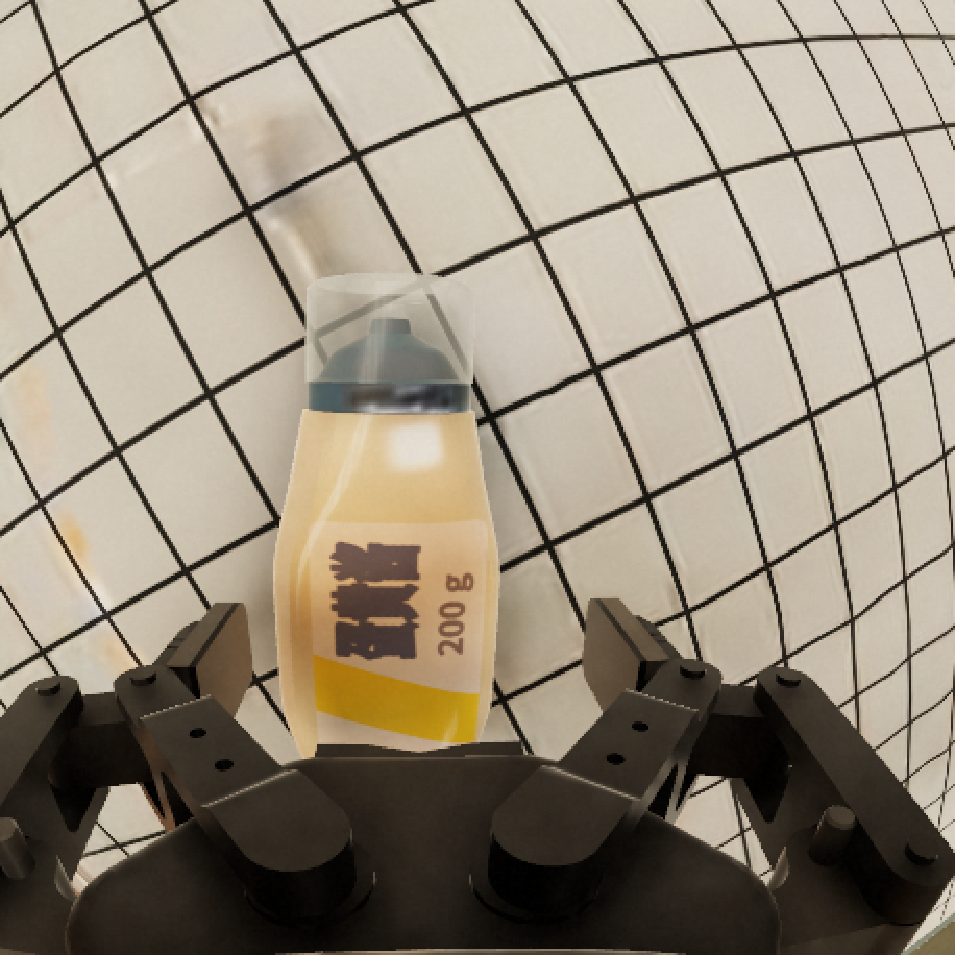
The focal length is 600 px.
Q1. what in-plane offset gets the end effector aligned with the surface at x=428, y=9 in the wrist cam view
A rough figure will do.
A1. Right: 0 inches, up: 8 inches.

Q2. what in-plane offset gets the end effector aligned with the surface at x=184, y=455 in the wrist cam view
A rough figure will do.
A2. Left: 3 inches, up: 2 inches.

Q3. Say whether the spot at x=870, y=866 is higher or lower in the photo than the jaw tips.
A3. Lower.

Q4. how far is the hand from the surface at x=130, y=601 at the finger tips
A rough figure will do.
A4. Approximately 4 inches.

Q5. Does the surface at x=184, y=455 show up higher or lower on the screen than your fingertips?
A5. Higher.

